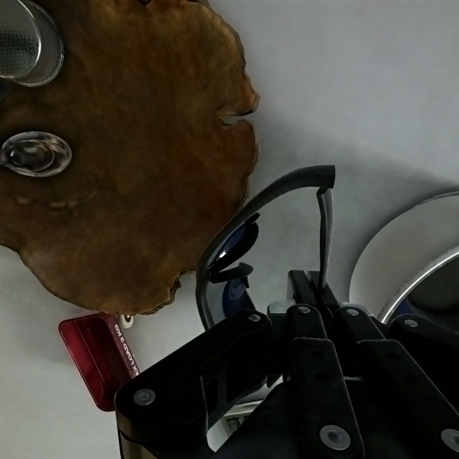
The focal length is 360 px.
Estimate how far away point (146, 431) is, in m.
0.083
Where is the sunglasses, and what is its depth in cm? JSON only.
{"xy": [227, 300], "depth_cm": 19.9}
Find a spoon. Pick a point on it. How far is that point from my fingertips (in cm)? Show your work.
Where the fingertips would meet: at (303, 288), depth ≈ 17.3 cm
Spoon: at (31, 151), depth ≈ 27.5 cm
Forward = object depth − fingertip depth = 27.5 − 17.3 = 10.2 cm
Right of the fingertips ≈ -18.8 cm
Down from the fingertips ≈ -9.7 cm
Straight-line distance = √(forward² + right² + down²) = √(10.2² + (-18.8)² + (-9.7)²) = 23.5 cm
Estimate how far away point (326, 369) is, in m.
0.091
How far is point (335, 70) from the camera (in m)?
0.245
